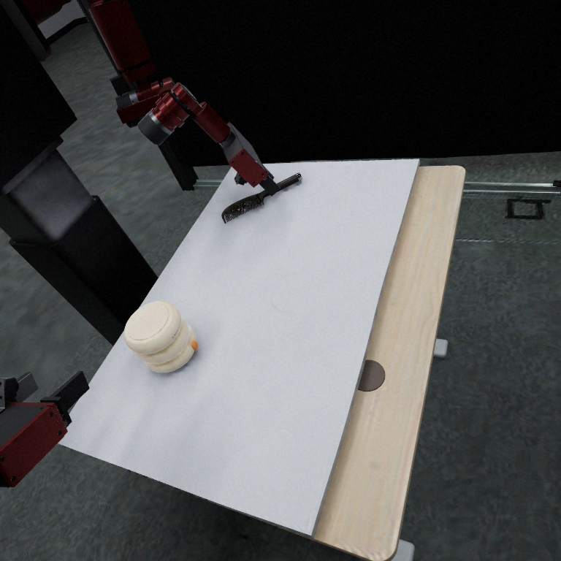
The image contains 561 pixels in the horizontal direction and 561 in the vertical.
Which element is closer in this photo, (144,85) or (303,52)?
(144,85)

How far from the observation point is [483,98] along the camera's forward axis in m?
1.575

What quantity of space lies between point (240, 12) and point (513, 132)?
3.664 ft

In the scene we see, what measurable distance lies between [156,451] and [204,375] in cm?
14.2

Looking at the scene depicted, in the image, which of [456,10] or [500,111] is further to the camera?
[500,111]

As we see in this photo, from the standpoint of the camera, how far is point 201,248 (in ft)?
3.313

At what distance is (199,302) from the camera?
896 millimetres

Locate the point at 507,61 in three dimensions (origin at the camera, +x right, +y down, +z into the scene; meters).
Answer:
(0.758, -0.731, 1.469)

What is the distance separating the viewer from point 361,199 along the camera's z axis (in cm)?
96.2

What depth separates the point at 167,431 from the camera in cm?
71.6

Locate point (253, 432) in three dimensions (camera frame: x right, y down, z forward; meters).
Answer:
(-0.041, 0.232, 0.671)

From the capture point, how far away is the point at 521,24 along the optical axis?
1.383m

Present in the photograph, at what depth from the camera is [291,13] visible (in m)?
1.601

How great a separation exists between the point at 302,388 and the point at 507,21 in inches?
55.22

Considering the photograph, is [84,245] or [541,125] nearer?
[84,245]

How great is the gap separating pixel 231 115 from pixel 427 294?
155.5 cm

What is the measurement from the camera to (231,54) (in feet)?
5.946
